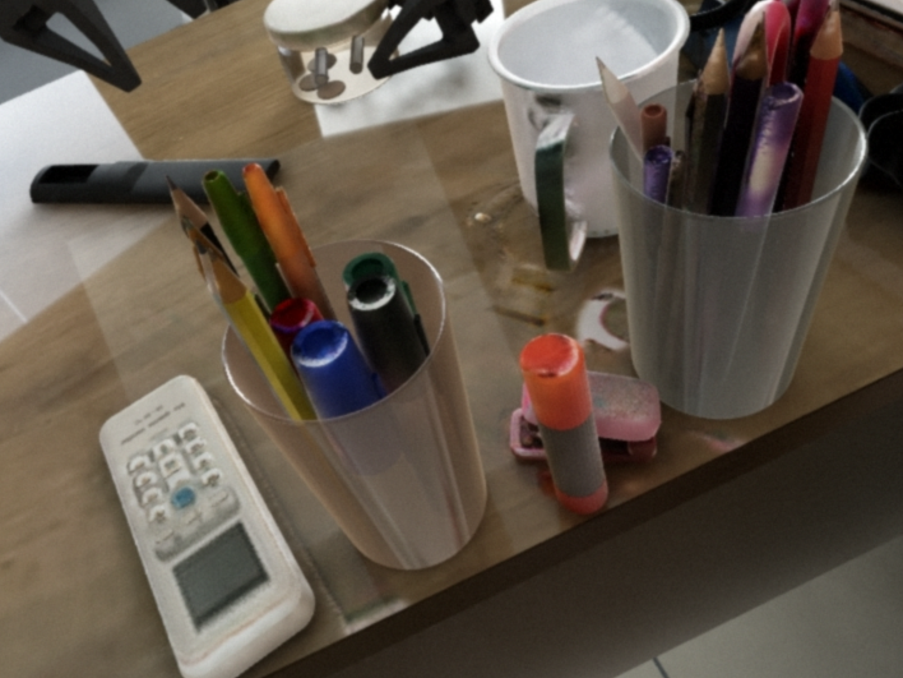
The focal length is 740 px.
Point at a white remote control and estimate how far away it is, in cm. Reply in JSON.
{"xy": [232, 590], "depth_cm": 28.1}
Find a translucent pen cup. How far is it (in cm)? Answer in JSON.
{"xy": [764, 290], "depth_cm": 23.2}
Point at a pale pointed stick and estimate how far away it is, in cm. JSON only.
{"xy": [617, 100], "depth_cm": 23.5}
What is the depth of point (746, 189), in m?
0.21
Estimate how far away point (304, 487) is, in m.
0.33
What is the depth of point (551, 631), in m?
0.46
